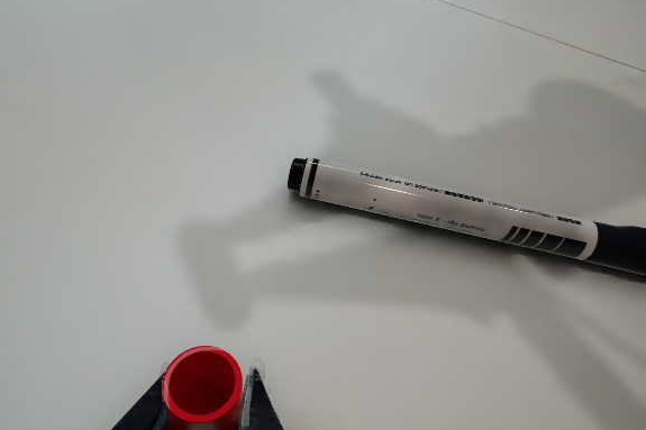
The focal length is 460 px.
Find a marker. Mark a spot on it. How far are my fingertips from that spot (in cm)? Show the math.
Where the fingertips would meet: pixel (211, 391), depth ≈ 10.8 cm
Marker: pixel (513, 229), depth ≈ 16.5 cm
Ahead = object depth − fingertip depth = 16.5 − 10.8 = 5.7 cm
Right of the fingertips ≈ 10.0 cm
Down from the fingertips ≈ -3.6 cm
Distance = √(ahead² + right² + down²) = √(5.7² + 10.0² + (-3.6)²) = 12.1 cm
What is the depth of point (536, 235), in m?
0.165
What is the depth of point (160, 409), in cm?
9.1
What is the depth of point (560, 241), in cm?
16.4
